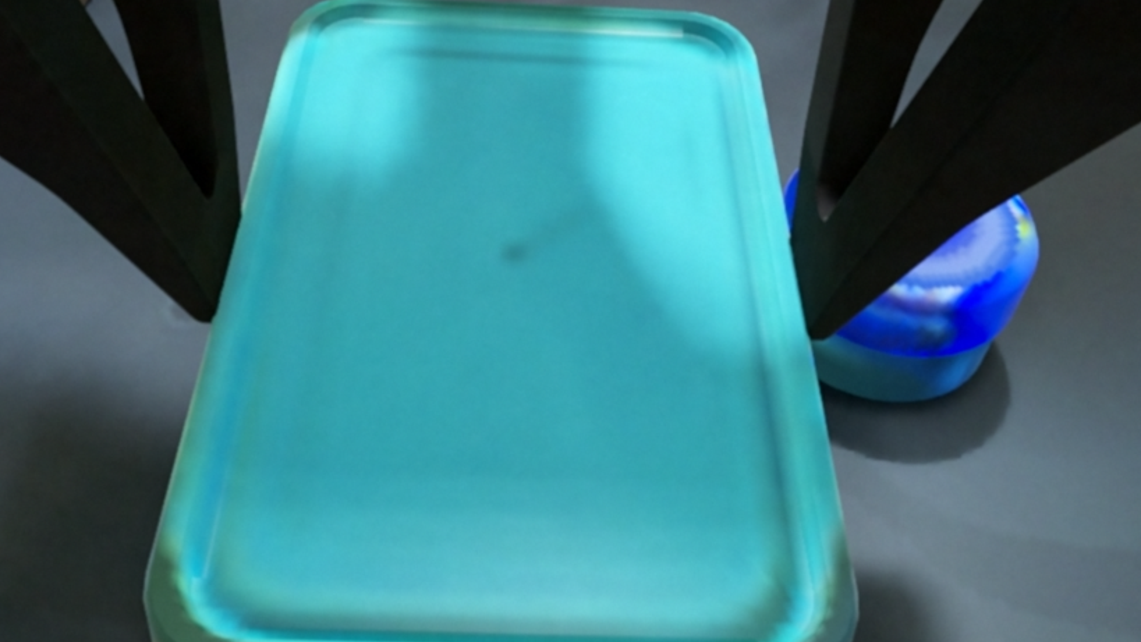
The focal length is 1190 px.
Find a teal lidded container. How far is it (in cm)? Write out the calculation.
Position in the image: (421, 275)
Edge pixels: (204, 349), (813, 362)
Size in the image = √((813 − 204)² + (362 − 349)²) = 609 px
Real size ≈ 6.7 cm
Distance from the camera = focal length × real size ÷ size in the image = 1190 × 6.7 ÷ 609 = 13.1 cm
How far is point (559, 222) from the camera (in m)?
0.149
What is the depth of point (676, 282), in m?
0.144
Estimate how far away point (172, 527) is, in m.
0.115
